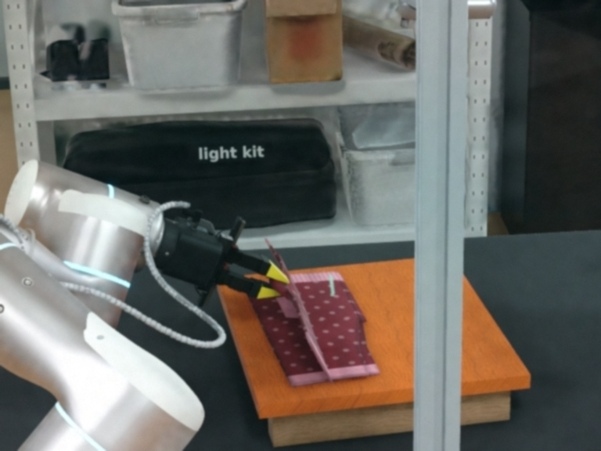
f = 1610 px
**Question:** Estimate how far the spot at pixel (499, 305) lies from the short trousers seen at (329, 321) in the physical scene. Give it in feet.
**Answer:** 1.2 feet

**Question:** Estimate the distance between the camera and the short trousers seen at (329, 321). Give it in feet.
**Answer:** 7.3 feet

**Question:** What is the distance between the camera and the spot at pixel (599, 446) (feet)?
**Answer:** 6.8 feet

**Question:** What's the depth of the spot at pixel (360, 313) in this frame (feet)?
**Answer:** 7.4 feet

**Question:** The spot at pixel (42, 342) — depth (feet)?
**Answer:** 5.0 feet

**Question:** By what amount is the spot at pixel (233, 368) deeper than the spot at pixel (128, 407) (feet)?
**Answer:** 2.6 feet

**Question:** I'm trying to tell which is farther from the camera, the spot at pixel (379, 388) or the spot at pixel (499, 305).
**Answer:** the spot at pixel (499, 305)

